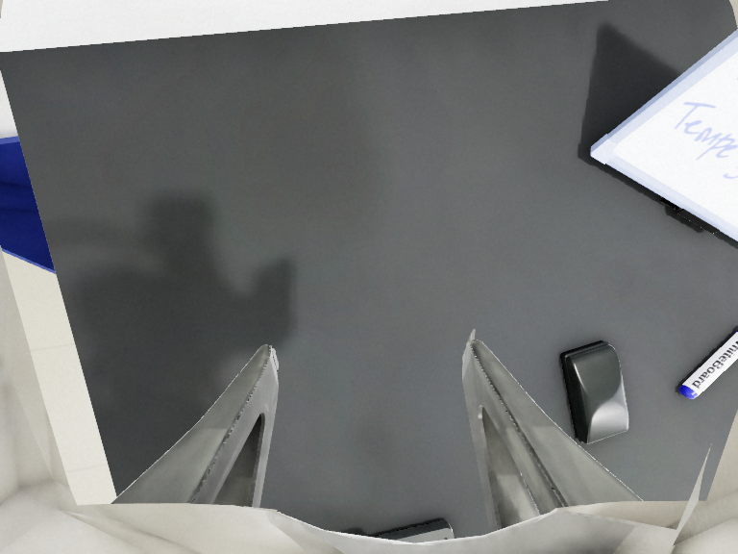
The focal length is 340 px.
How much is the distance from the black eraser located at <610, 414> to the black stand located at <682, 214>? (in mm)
228
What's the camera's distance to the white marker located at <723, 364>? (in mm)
390
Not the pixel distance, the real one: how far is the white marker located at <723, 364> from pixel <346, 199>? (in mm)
466
